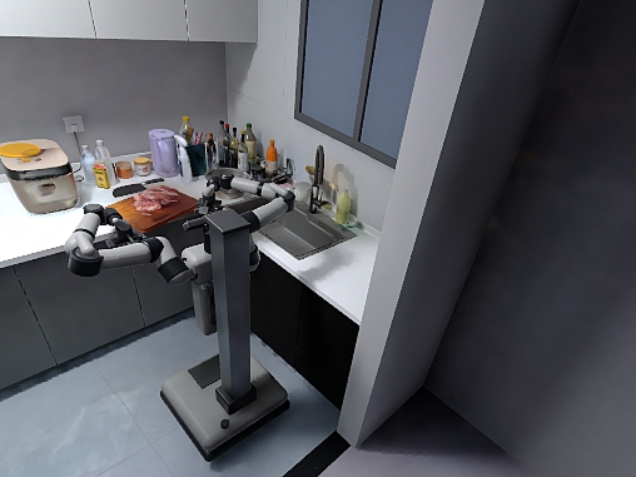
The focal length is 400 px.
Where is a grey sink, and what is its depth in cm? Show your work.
Position in the image: (307, 238)
Edge pixels: (290, 252), (313, 215)
Apparent size = sqrt((313 - 290)**2 + (252 - 215)**2) = 44 px
True size ~ 26.9 cm
Depth = focal length * true size / apparent size = 400 * 26.9 / 44 = 244.5 cm
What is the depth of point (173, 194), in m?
2.221
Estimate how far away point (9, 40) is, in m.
1.870
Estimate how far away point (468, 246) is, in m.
1.787
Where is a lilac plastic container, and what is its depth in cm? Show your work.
Position in the image: (167, 159)
Edge pixels: (162, 140), (167, 177)
Apparent size = sqrt((167 - 162)**2 + (177 - 140)**2) = 37 px
True size ~ 22.1 cm
Depth = focal length * true size / apparent size = 400 * 22.1 / 37 = 238.9 cm
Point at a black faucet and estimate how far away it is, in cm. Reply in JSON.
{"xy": [321, 159], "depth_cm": 206.1}
